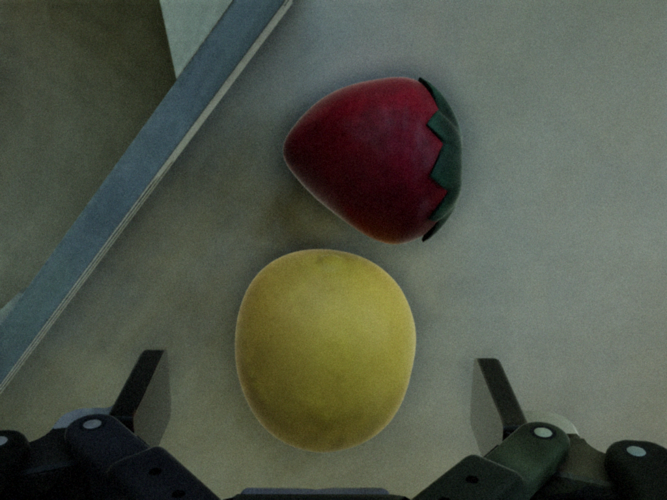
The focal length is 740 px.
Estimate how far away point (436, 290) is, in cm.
24.5
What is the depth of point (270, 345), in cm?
19.9
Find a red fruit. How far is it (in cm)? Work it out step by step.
Location: (357, 152)
Opposite edges: (324, 97), (453, 211)
Size in pixels = sqrt((453 - 324)^2 + (211 - 97)^2) = 172 px
Actual size: about 4.7 cm
Distance = focal length * actual size / size in pixels = 740 * 4.7 / 172 = 20.2 cm
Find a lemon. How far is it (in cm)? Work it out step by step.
Location: (344, 371)
Opposite edges: (325, 249), (325, 452)
Size in pixels = 452 - 249 = 203 px
Actual size: about 5.8 cm
Distance = focal length * actual size / size in pixels = 740 * 5.8 / 203 = 21.1 cm
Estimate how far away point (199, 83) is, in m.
0.169
